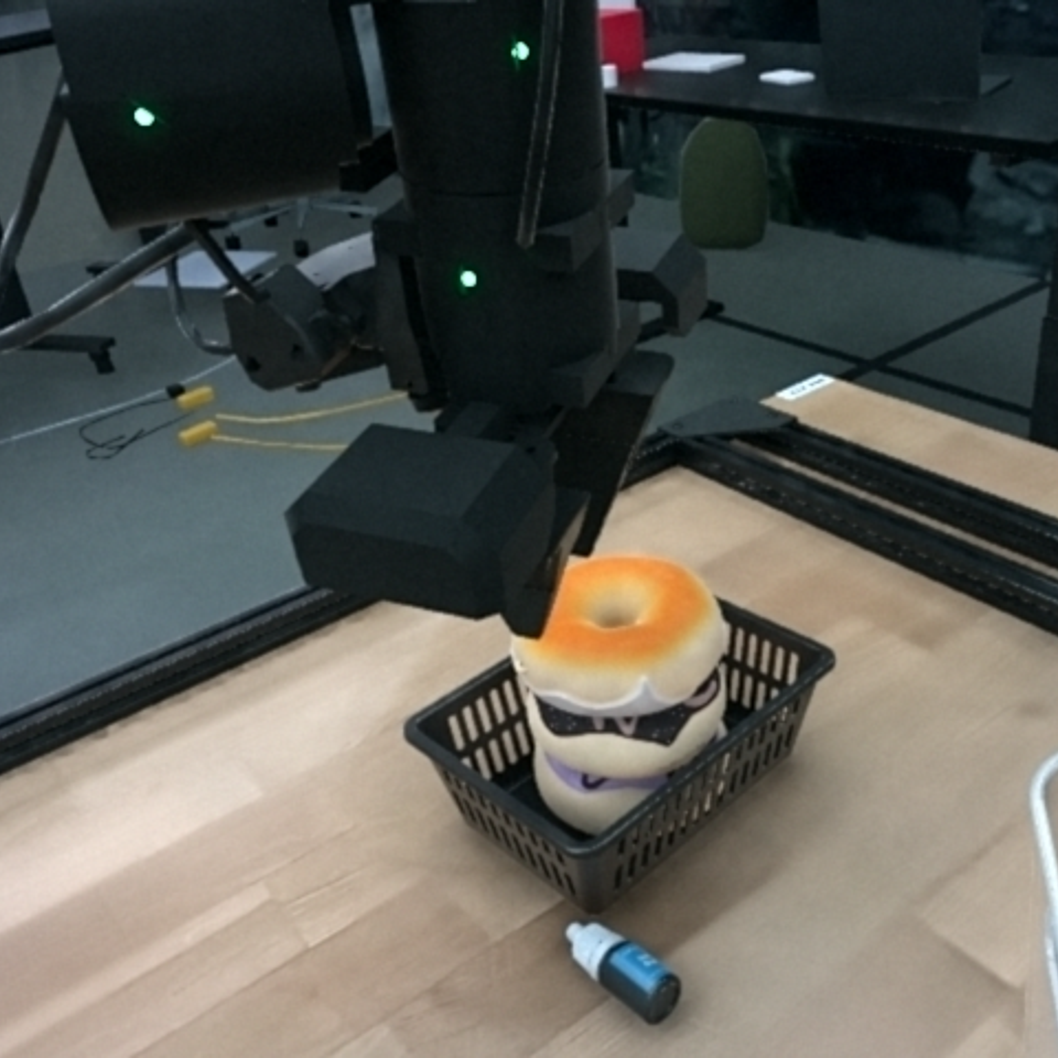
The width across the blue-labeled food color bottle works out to 0.018 m.
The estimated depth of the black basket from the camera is 0.404 m.
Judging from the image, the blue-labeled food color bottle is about 0.048 m long.
